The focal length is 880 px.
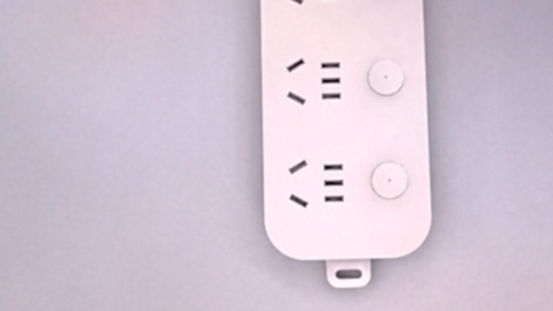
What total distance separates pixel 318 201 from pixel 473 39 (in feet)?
0.343

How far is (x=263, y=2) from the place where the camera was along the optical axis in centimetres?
36.5

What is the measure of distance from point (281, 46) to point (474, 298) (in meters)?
0.136

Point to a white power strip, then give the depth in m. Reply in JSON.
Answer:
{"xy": [350, 21], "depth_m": 0.361}

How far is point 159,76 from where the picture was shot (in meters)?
0.397

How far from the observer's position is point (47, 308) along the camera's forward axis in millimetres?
391

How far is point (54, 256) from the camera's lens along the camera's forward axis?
15.48 inches

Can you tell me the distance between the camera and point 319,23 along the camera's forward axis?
362mm

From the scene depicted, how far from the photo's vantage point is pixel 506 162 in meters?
0.382

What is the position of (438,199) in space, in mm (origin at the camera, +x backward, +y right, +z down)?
(-383, 71, 19)

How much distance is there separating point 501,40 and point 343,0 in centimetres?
7.7

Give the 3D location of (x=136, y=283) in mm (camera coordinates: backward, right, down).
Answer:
(-389, -61, 56)

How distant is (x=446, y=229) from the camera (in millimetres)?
381

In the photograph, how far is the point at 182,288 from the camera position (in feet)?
1.272

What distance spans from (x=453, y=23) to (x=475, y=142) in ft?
0.177
